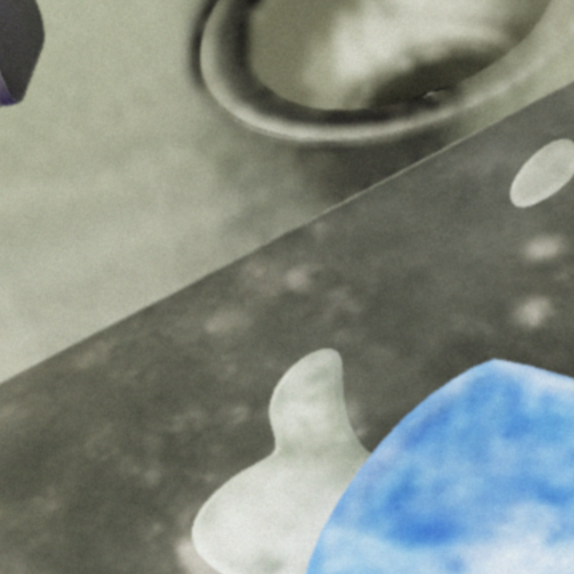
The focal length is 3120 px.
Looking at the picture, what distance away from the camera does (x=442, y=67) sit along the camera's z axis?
0.885 meters

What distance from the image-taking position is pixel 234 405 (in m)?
0.500

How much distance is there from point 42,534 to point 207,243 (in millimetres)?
298

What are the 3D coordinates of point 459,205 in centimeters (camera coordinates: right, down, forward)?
(2.9, -1.4, 52.1)

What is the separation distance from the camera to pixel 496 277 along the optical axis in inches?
19.85

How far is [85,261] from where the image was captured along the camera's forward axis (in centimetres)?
79.2

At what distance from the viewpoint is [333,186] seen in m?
0.787

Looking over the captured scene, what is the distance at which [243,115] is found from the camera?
0.826 metres

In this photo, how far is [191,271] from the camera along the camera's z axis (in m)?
0.777

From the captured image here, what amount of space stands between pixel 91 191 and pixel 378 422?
1.109 ft

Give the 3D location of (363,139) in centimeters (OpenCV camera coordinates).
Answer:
(2.0, -3.8, 79.9)

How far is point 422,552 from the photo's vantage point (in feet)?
1.421

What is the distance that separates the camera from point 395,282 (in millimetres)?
511

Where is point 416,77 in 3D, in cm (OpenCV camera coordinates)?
(3.7, -6.0, 88.6)
